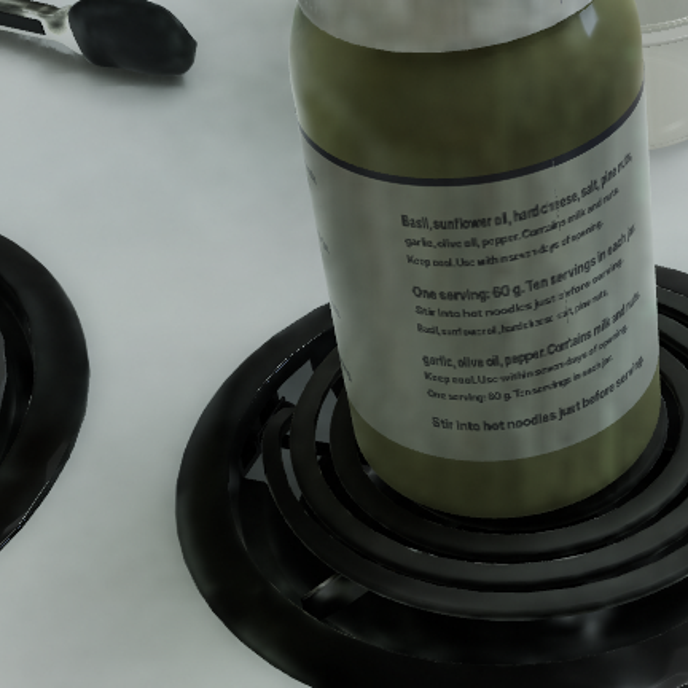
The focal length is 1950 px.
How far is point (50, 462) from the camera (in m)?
0.57
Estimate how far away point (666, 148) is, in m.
0.67
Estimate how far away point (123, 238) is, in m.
0.66
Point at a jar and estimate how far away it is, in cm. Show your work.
Position in the image: (483, 303)
Opposite edges: (323, 264), (652, 246)
Apparent span = sqrt((652 - 323)**2 + (264 - 246)**2) = 329 px
Physical span ~ 8.2 cm
Distance from the camera = focal length * physical span / apparent span = 1950 * 8.2 / 329 = 48.6 cm
